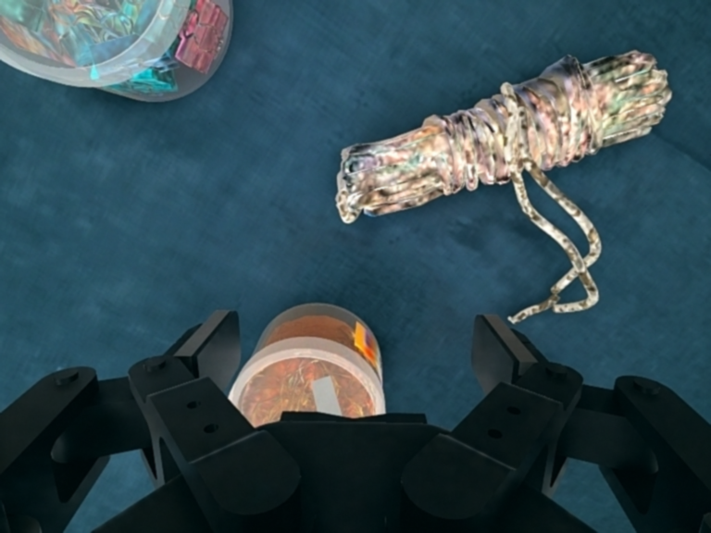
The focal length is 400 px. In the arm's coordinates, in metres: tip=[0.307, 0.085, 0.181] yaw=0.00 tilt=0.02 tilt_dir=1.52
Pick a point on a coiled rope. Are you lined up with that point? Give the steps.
Coiled rope: at (366, 179)
Where the gripper would land: (357, 263)
Gap right in the image ~ 0.003 m
Gap up in the image ~ 0.054 m
Image right, in the arm's axes = (cos(yaw), sin(yaw)) = (cos(0.00), sin(0.00)) = (1.000, 0.000)
Image up, in the arm's axes = (-sin(yaw), cos(yaw)) = (0.000, 1.000)
Move = gap right * image right + gap up * image up = 0.003 * (1.000, 0.000) + 0.054 * (0.000, 1.000) = (0.003, 0.054) m
Goal = tip + move = (0.307, 0.085) + (0.003, 0.054) = (0.310, 0.139) m
Distance to move = sqrt(0.003**2 + 0.054**2) = 0.054 m
Lined up (within 0.02 m)? 0.054 >= 0.02, so no
